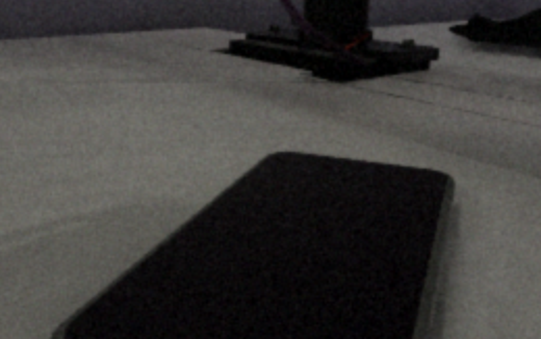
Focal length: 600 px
point (71, 227) rearward offset from the phone at (294, 290) - 5 cm
point (440, 13) rearward offset from point (350, 165) - 96 cm
point (217, 63) rearward offset from point (298, 17) - 8 cm
depth at point (419, 265) - 16 cm
point (350, 283) z distance from camera - 15 cm
